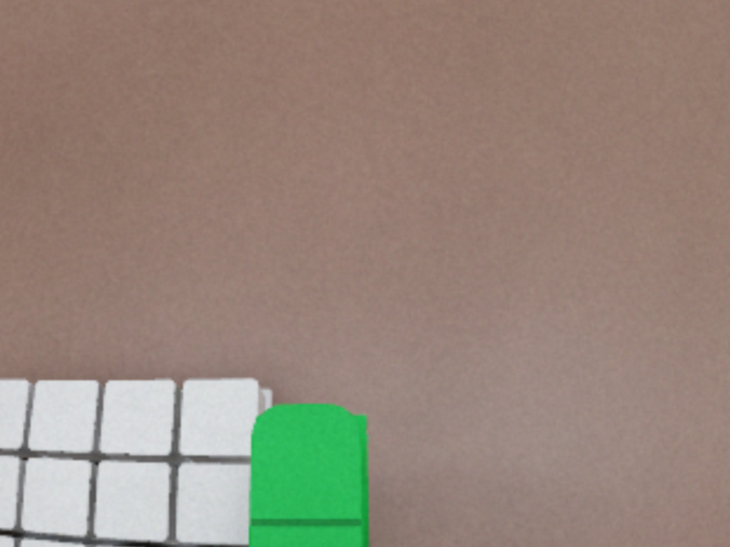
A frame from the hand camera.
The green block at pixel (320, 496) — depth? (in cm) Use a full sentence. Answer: Looking through the camera, the green block at pixel (320, 496) is about 13.8 cm away.
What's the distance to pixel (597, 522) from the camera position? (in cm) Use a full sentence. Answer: The distance from the camera to pixel (597, 522) is 22.1 cm.
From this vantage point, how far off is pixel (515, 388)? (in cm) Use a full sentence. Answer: Seen from the camera, pixel (515, 388) lies at a depth of 24.7 cm.
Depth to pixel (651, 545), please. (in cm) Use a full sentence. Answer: The range from the camera to pixel (651, 545) is 21.6 cm.
